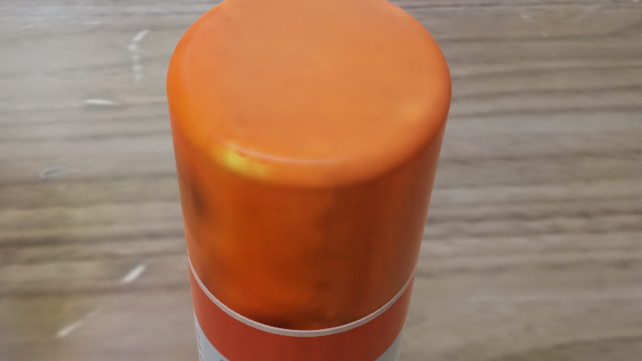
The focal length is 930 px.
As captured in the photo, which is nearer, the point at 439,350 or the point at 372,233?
the point at 372,233

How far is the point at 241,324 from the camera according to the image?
9.7 cm

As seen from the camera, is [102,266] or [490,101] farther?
[490,101]

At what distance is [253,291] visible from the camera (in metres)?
0.09

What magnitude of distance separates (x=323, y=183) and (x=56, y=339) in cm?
12.5

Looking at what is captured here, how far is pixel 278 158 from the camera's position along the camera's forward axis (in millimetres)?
77

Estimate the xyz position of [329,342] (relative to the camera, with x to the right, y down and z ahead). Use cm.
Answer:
(0.1, 1.7, 9.8)

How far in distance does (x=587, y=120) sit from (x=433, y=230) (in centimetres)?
5.5

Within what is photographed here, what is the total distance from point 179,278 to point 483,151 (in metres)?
0.08

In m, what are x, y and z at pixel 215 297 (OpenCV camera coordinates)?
(-0.011, 0.012, 0.097)

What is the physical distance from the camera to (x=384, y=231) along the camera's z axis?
0.09 meters

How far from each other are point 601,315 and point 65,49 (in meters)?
0.15

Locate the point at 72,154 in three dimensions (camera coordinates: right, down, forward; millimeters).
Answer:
(-59, -6, 219)

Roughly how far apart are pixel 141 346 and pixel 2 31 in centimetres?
10.6

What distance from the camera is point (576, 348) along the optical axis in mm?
190

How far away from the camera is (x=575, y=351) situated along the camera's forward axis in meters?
0.19

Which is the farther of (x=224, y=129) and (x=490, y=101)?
(x=490, y=101)

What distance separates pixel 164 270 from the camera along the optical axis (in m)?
0.20

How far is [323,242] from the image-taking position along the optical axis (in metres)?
0.08

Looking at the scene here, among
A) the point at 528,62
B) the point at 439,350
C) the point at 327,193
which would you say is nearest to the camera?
the point at 327,193

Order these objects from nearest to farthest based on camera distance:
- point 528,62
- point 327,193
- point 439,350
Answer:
1. point 327,193
2. point 439,350
3. point 528,62

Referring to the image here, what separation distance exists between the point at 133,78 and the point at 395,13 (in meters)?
0.16

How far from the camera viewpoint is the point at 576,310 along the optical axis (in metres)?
0.20
